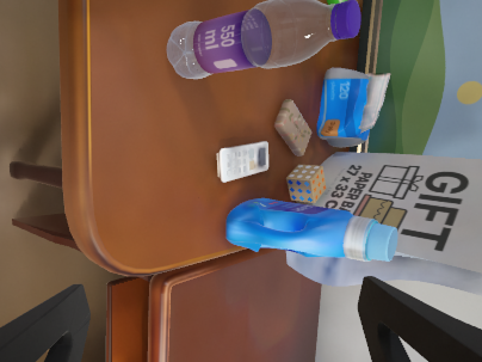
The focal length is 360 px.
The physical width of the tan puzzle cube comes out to 75 mm.
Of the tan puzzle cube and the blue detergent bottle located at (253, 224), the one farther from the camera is the tan puzzle cube.
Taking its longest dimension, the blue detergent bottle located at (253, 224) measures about 208 mm.
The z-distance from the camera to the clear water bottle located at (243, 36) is 360 mm.
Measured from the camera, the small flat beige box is 652 mm away.
